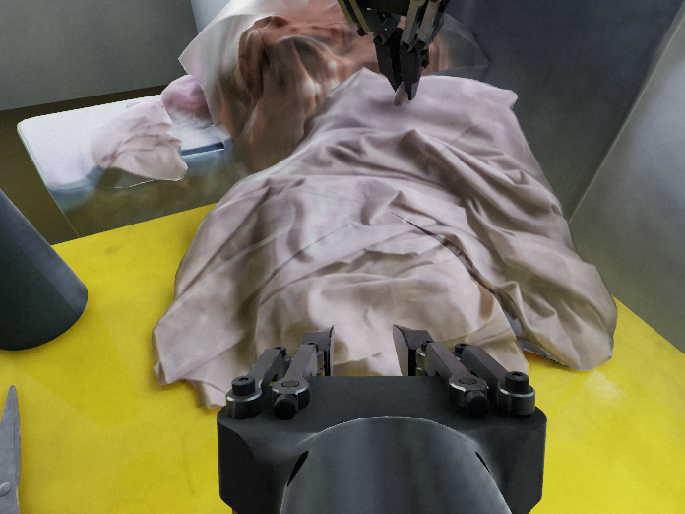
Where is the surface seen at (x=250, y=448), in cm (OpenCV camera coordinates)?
(-2.3, 4.8, 10.2)

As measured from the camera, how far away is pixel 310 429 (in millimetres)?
106

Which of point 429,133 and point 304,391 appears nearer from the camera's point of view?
point 304,391

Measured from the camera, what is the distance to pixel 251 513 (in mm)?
105

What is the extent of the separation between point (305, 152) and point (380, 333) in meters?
0.175

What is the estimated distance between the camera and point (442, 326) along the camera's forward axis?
274 millimetres

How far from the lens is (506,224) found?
0.334 meters

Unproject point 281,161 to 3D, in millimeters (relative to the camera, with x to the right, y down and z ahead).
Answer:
(-56, -87, 375)

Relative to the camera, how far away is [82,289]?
0.326 meters

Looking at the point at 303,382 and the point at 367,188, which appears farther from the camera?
the point at 367,188

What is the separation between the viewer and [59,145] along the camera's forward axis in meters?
0.508

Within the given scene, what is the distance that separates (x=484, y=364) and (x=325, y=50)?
1.290 feet

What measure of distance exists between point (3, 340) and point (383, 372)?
0.877 feet

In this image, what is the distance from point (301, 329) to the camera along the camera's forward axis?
26.8 cm

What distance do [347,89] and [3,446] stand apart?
0.366 meters

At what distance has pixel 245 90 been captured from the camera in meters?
0.467

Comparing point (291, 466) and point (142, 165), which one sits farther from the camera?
point (142, 165)

